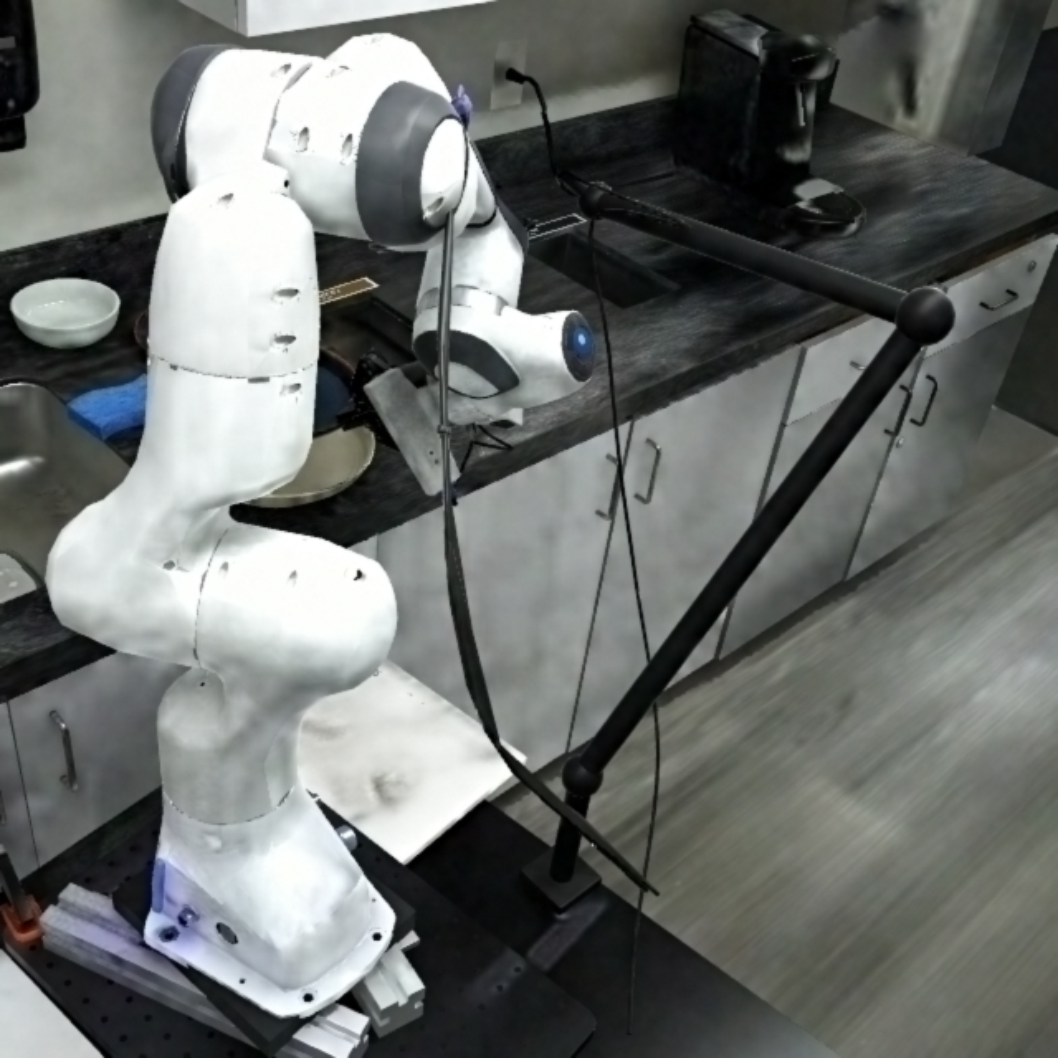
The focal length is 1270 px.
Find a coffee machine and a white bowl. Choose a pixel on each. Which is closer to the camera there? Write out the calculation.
Coffee machine: at (743, 134), depth ≈ 229.9 cm
White bowl: at (76, 311), depth ≈ 175.0 cm
Compare the depths: 175.0 < 229.9
Closer: white bowl
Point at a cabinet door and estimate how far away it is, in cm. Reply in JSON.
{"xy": [924, 460], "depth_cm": 268.7}
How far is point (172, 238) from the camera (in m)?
0.783
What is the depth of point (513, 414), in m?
1.380
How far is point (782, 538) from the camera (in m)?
2.393
